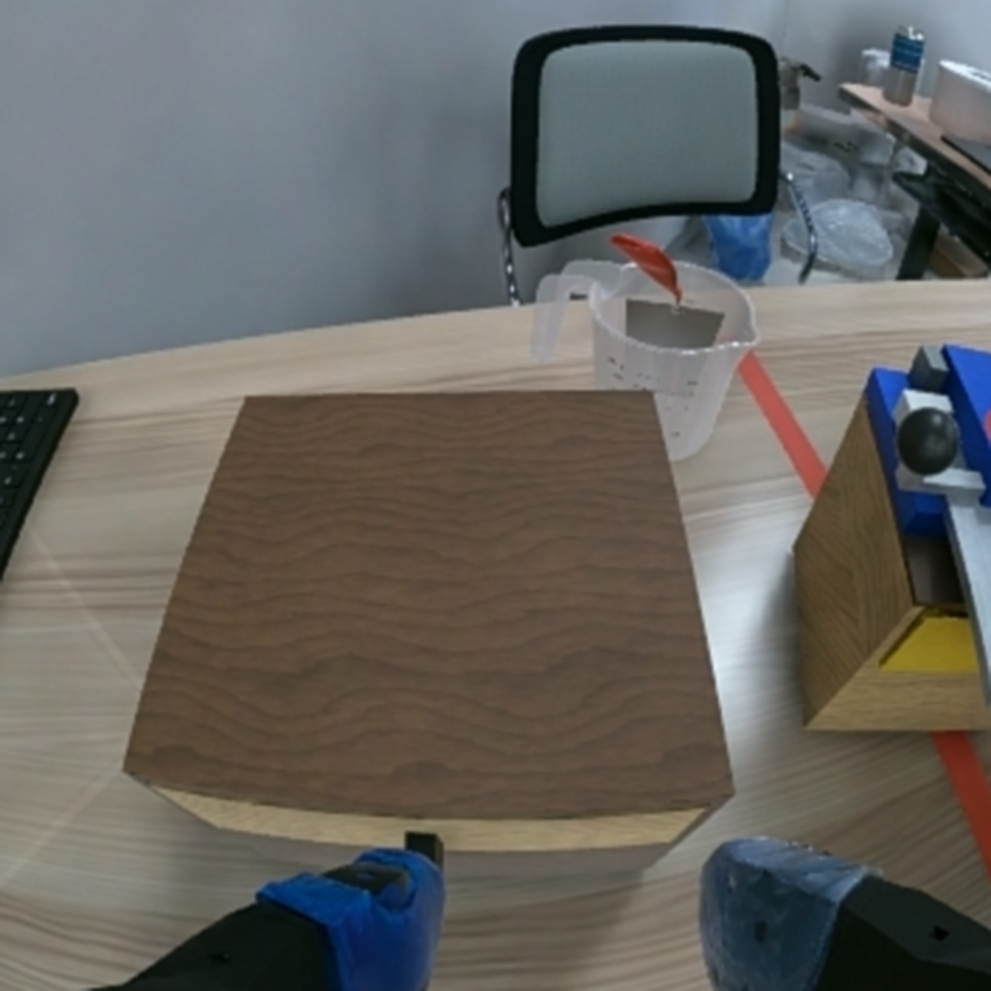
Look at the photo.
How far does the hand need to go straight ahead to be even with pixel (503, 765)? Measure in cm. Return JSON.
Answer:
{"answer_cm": 5.8}
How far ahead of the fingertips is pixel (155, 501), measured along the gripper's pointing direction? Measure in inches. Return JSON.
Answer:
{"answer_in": 10.7}
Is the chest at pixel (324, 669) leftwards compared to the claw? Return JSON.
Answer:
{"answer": true}
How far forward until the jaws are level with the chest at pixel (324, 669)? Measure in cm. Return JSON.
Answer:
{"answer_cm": 7.4}
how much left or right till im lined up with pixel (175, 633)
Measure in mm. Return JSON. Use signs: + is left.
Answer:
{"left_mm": 105}
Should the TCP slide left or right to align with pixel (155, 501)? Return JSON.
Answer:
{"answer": "left"}
